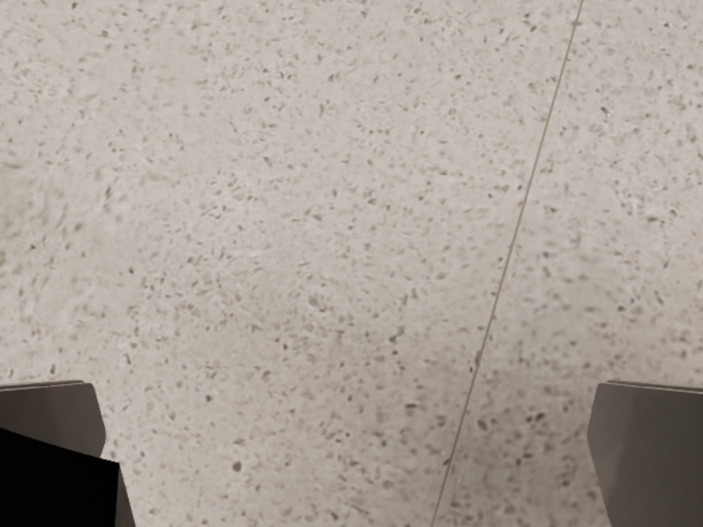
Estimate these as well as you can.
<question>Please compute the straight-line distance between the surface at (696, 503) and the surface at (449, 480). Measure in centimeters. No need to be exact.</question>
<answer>16</answer>
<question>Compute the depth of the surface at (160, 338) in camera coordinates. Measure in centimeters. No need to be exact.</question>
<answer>26</answer>
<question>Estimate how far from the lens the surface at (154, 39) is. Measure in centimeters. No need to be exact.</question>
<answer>29</answer>
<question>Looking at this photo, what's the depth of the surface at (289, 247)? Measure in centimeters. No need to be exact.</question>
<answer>26</answer>
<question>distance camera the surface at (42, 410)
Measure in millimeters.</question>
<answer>106</answer>
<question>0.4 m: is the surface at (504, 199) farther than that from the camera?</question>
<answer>No.</answer>
